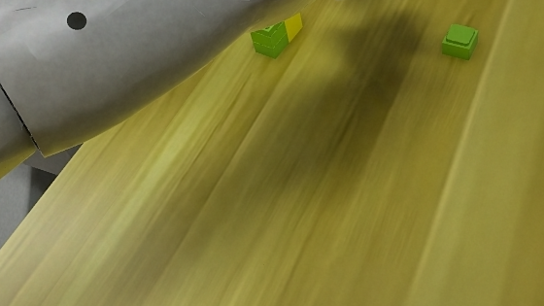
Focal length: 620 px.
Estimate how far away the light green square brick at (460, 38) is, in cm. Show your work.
True span ≈ 3.7 cm
Opposite edges: (456, 57), (463, 26)
Span in pixels = √((463 − 456)² + (57 − 26)²) = 32 px
Distance = focal length × true span ÷ span in pixels = 620 × 3.7 ÷ 32 = 71.7 cm
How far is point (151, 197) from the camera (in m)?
0.668
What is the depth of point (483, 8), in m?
0.762
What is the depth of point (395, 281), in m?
0.555
